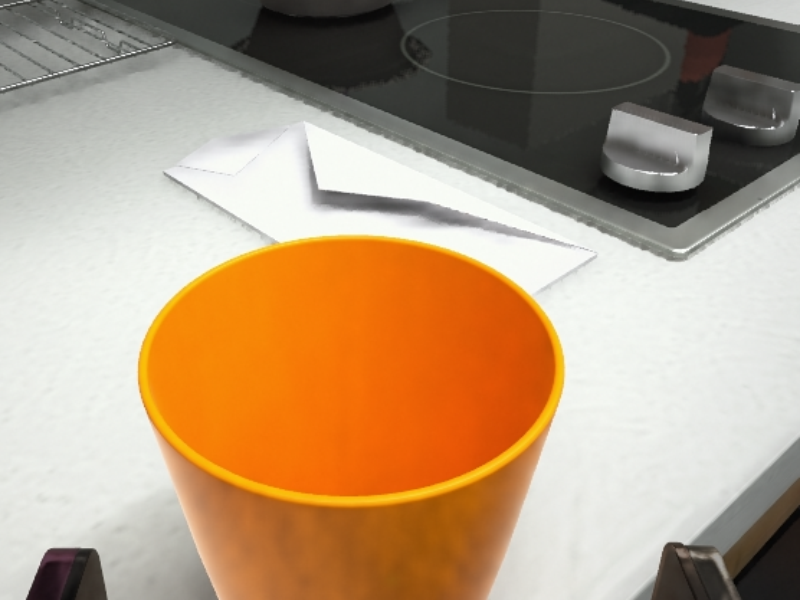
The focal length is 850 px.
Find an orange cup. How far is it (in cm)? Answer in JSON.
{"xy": [417, 369], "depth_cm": 19.1}
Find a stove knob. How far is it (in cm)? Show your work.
Location: (672, 161)
Edge pixels: (605, 138), (706, 164)
Size in the image = √((706 - 605)² + (164 - 138)²) = 104 px
True size ≈ 4.2 cm
Depth = focal length × true size / size in the image = 850 × 4.2 / 104 = 34.3 cm
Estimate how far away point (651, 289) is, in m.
0.30
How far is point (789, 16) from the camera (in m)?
0.58
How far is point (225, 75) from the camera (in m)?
0.50
